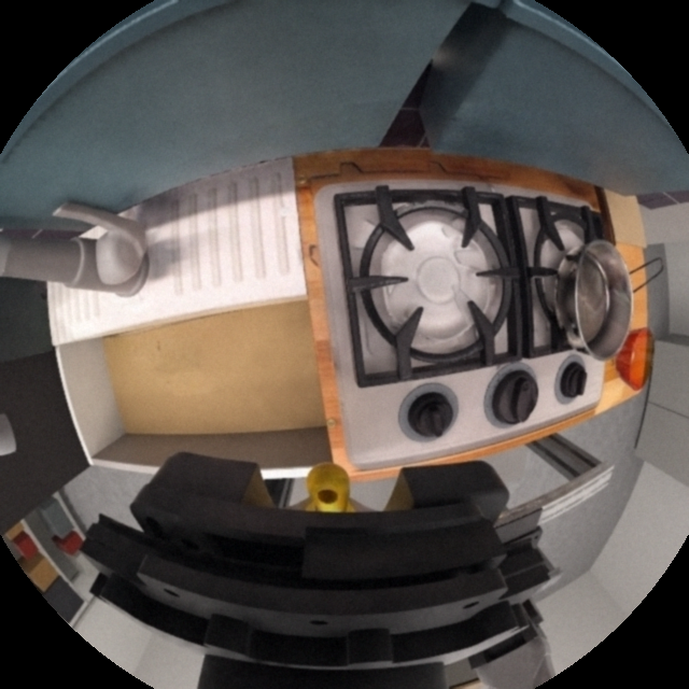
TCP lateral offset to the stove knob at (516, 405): right by 6 in
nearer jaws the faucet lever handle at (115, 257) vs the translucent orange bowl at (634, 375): the faucet lever handle
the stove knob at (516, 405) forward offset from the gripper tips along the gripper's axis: 2 in
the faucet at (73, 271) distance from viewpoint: 4 in
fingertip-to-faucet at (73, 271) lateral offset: left by 7 in
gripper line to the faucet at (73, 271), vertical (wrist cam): up by 6 in
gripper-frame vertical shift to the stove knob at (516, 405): up by 1 in
